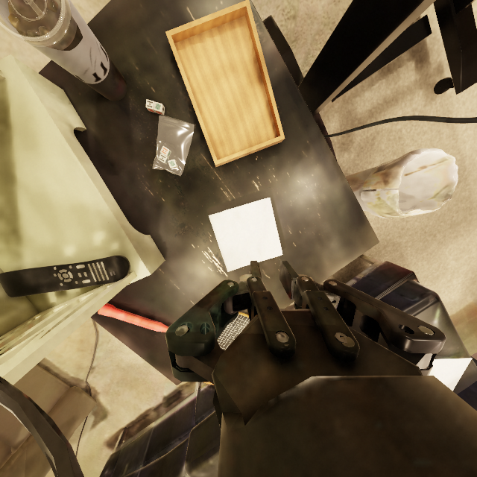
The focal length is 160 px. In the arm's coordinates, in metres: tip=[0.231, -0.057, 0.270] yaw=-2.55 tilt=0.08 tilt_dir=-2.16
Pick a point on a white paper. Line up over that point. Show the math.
White paper: pixel (240, 227)
Where the gripper would land: (242, 226)
Error right in the picture ~ -0.004 m
Error up in the picture ~ -0.003 m
Picture right, in the arm's axes = (cos(yaw), sin(yaw)) = (cos(-2.55), sin(-2.55)) = (-0.830, -0.558)
Picture up, in the arm's axes = (-sin(yaw), cos(yaw)) = (0.558, -0.830)
Move = error right * picture right + error up * picture up = -0.004 * (-0.830, -0.558) + (-0.003) * (0.558, -0.830) = (0.002, 0.005) m
Target = tip + move = (0.231, -0.057) + (0.002, 0.005) = (0.233, -0.052) m
Length of the move = sqrt(0.002**2 + 0.005**2) = 0.005 m
Lined up before moving (within 0.02 m)? 0.005 < 0.02, so yes
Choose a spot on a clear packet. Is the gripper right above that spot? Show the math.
Clear packet: pixel (168, 156)
Where the gripper would land: (242, 226)
Error right in the picture ~ -0.170 m
Error up in the picture ~ 0.163 m
Picture right, in the arm's axes = (cos(yaw), sin(yaw)) = (cos(-2.55), sin(-2.55)) = (-0.830, -0.558)
Picture up, in the arm's axes = (-sin(yaw), cos(yaw)) = (0.558, -0.830)
Move = error right * picture right + error up * picture up = -0.170 * (-0.830, -0.558) + 0.163 * (0.558, -0.830) = (0.232, -0.040) m
Target = tip + move = (0.231, -0.057) + (0.232, -0.040) = (0.463, -0.097) m
Length of the move = sqrt(0.232**2 + (-0.040)**2) = 0.235 m
Lined up (within 0.02 m)? 0.235 >= 0.02, so no
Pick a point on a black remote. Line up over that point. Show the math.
Black remote: pixel (69, 276)
Where the gripper would land: (242, 226)
Error right in the picture ~ -0.347 m
Error up in the picture ~ -0.075 m
Picture right, in the arm's axes = (cos(yaw), sin(yaw)) = (cos(-2.55), sin(-2.55)) = (-0.830, -0.558)
Picture up, in the arm's axes = (-sin(yaw), cos(yaw)) = (0.558, -0.830)
Move = error right * picture right + error up * picture up = -0.347 * (-0.830, -0.558) + (-0.075) * (0.558, -0.830) = (0.246, 0.256) m
Target = tip + move = (0.231, -0.057) + (0.246, 0.256) = (0.477, 0.199) m
Length of the move = sqrt(0.246**2 + 0.256**2) = 0.355 m
Lined up before moving (within 0.02 m)? 0.355 >= 0.02, so no
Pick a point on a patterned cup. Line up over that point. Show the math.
Patterned cup: pixel (83, 55)
Where the gripper would land: (242, 226)
Error right in the picture ~ -0.250 m
Error up in the picture ~ 0.277 m
Picture right, in the arm's axes = (cos(yaw), sin(yaw)) = (cos(-2.55), sin(-2.55)) = (-0.830, -0.558)
Picture up, in the arm's axes = (-sin(yaw), cos(yaw)) = (0.558, -0.830)
Move = error right * picture right + error up * picture up = -0.250 * (-0.830, -0.558) + 0.277 * (0.558, -0.830) = (0.362, -0.090) m
Target = tip + move = (0.231, -0.057) + (0.362, -0.090) = (0.593, -0.147) m
Length of the move = sqrt(0.362**2 + (-0.090)**2) = 0.373 m
Lined up before moving (within 0.02 m)? 0.373 >= 0.02, so no
